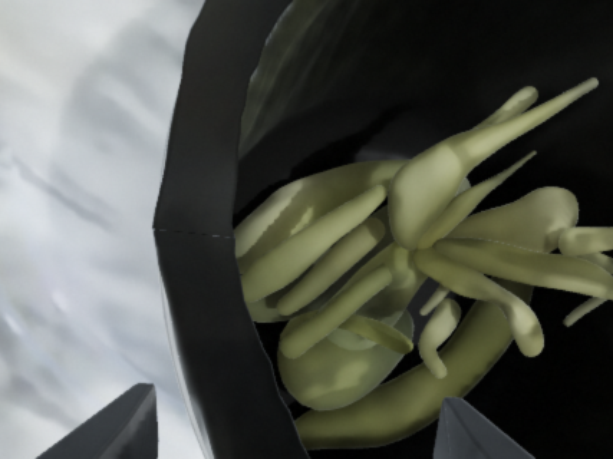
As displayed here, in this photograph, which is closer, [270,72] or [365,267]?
[270,72]

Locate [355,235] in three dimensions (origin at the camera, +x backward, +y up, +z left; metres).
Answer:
(-0.328, -0.003, -0.023)

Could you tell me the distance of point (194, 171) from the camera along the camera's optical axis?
15.8 cm

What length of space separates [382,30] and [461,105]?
0.101 metres

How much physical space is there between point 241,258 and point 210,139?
20.4 centimetres

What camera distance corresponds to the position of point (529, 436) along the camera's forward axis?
0.387 meters

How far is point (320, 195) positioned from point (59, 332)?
0.159 meters

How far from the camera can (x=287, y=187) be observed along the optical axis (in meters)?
0.382

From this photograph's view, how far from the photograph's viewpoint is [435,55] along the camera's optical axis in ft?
1.113

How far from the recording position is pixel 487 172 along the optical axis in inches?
16.82

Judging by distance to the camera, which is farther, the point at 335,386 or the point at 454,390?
the point at 454,390

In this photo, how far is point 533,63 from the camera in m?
0.332

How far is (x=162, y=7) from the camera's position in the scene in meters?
0.418

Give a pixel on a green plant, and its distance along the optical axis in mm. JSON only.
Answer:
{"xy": [342, 336], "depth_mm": 353}

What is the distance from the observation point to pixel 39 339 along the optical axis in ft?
1.213

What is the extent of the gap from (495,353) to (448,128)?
5.26 inches

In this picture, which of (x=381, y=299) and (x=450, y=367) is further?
(x=450, y=367)

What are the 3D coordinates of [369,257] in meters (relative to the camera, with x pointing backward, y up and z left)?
(-0.374, -0.015, -0.034)
